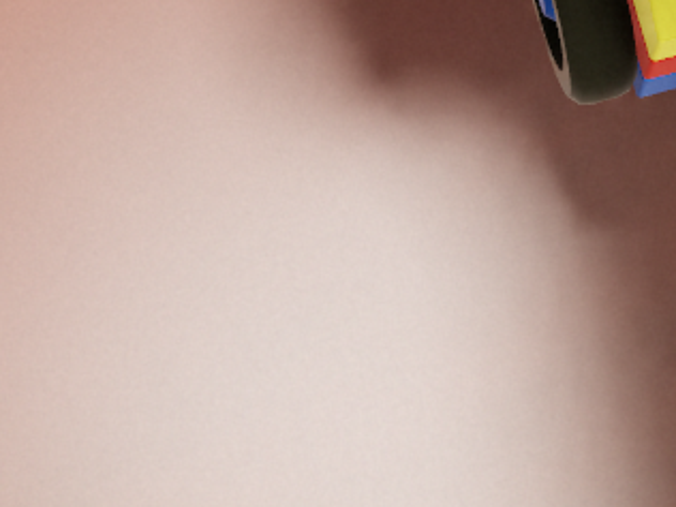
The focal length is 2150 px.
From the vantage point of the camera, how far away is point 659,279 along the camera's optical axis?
34.4 centimetres

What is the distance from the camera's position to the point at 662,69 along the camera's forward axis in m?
0.24

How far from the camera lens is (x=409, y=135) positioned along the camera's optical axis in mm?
349

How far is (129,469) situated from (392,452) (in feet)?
0.14

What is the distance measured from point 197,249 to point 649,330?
74 mm

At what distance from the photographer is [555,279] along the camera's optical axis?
13.57 inches

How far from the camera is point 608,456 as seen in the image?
1.118 ft

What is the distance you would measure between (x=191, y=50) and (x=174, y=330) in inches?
1.83

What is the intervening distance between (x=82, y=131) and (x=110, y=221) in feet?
0.05

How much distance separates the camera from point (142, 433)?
0.35 metres

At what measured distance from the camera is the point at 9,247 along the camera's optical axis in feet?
1.15

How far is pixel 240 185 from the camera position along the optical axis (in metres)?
0.35

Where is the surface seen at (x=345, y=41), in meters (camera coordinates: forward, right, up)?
(0.352, 0.001, 0.035)

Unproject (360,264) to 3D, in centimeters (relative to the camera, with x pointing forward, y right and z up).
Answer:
(34.7, 0.4, -0.2)
